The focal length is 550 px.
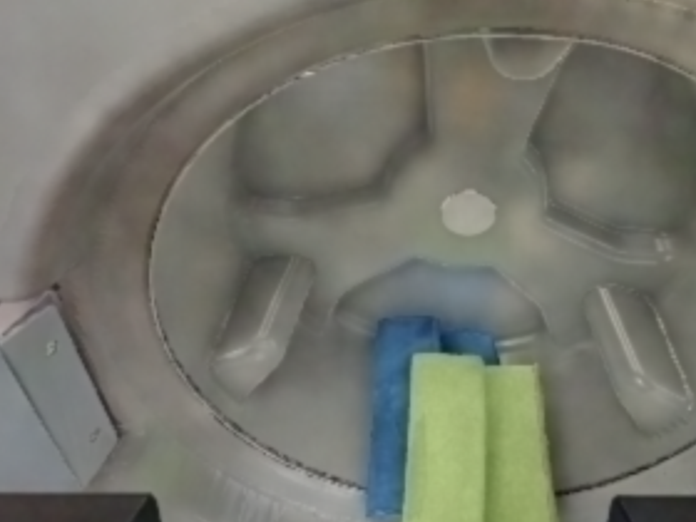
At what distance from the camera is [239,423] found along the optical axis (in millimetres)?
259

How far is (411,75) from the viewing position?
227 mm

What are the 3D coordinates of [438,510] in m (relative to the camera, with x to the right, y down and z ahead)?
(0.040, 0.098, 0.244)

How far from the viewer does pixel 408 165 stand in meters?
0.24

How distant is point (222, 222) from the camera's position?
0.862 ft

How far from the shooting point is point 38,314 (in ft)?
0.57

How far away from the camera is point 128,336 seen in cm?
21.2

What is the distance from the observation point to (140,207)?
172mm

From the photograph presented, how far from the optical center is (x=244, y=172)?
27.1 cm

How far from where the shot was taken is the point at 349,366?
0.32 metres

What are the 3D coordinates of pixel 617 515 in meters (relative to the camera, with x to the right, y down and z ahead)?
(0.023, 0.021, 0.049)
